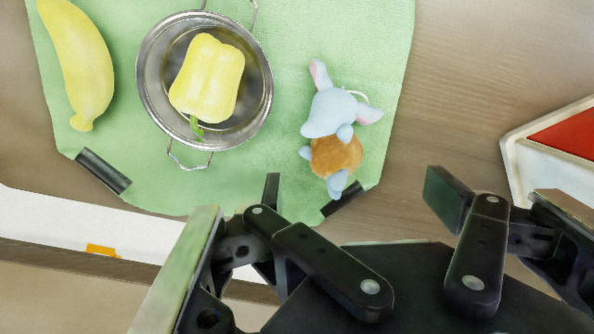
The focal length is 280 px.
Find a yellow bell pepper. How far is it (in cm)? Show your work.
Position in the image: (200, 79)
Edge pixels: (190, 125), (226, 44)
Apparent size = √((226 − 190)² + (125 − 44)²) = 89 px
Actual size ≈ 6.7 cm
Distance from the camera = focal length × actual size / apparent size = 280 × 6.7 / 89 = 21.1 cm
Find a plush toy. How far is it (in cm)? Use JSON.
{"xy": [342, 148], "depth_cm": 22.2}
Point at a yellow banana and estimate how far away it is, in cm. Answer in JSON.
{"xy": [81, 51], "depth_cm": 19.7}
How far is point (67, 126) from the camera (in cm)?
24.6
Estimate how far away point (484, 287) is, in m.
0.069
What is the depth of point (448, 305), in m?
0.072
